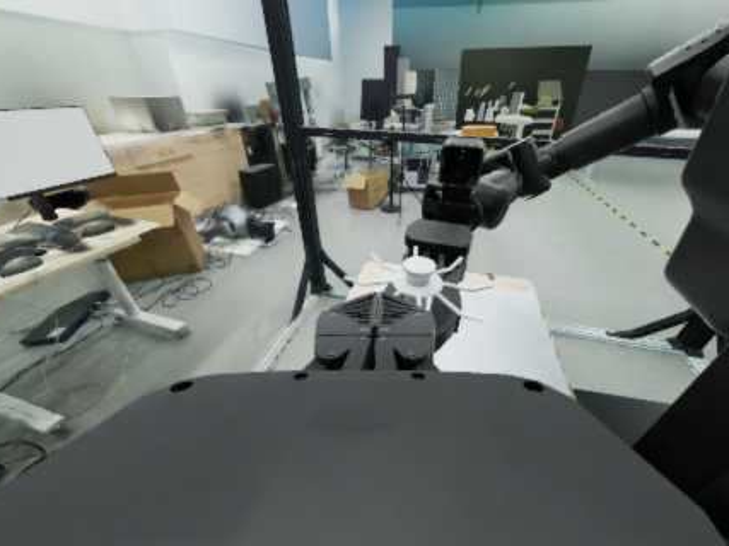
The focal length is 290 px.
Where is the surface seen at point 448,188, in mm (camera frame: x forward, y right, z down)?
(349, 108, -106)

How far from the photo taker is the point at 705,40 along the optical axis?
395 mm

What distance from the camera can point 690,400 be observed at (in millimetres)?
553

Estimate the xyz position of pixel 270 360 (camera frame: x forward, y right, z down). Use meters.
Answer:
(1.467, -0.450, 0.434)

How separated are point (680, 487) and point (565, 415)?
36.88 inches

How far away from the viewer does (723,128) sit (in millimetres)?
338

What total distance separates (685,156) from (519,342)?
115.7 cm

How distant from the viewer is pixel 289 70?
1.299 meters

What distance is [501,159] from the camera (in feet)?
1.989

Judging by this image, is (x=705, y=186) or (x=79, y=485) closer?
(x=79, y=485)

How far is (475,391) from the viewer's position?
2.05 inches

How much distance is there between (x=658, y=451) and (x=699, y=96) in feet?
2.485

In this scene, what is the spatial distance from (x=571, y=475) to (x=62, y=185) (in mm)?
1950

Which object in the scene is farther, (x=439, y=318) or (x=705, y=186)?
(x=705, y=186)

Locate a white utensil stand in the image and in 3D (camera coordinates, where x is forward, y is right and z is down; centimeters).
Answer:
[419, 285], at (21.1, 4.3, 0.9)

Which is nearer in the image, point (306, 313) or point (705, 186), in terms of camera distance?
point (705, 186)

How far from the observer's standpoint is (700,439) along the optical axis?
52.3 cm

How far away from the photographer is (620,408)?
850mm
